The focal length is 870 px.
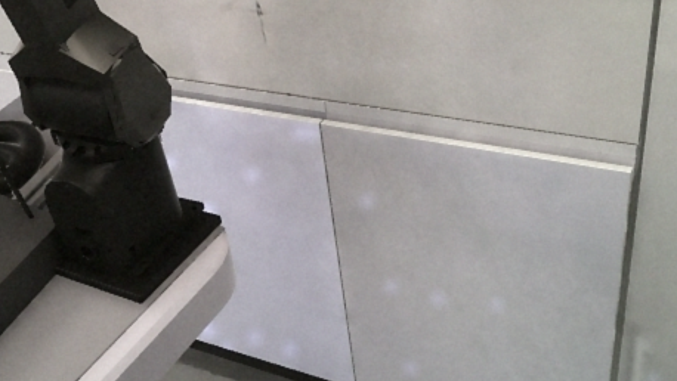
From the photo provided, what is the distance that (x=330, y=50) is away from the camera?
41.35 inches

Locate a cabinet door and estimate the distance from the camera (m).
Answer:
(503, 313), 1.155 m

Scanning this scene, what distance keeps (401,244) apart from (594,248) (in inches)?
9.92

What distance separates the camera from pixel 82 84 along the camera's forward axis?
59.6cm

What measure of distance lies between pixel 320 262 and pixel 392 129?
10.65 inches

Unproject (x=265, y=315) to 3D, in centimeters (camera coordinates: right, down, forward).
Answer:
(-11.7, 19.9, 139.0)

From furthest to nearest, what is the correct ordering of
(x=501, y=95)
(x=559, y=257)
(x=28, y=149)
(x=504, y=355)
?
1. (x=504, y=355)
2. (x=559, y=257)
3. (x=501, y=95)
4. (x=28, y=149)

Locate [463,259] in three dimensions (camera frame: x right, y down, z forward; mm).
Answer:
(160, 88, 1131)

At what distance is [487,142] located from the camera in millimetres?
1026

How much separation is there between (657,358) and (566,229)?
0.707 feet

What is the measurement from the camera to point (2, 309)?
0.62 meters

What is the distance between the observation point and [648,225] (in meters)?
0.99

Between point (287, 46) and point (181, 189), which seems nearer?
point (287, 46)

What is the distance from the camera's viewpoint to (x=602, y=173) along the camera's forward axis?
969 millimetres

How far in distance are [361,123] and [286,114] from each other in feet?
0.35

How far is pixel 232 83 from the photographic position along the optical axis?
1.15m

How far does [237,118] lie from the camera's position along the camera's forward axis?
45.93 inches

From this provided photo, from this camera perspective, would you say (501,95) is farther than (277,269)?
No
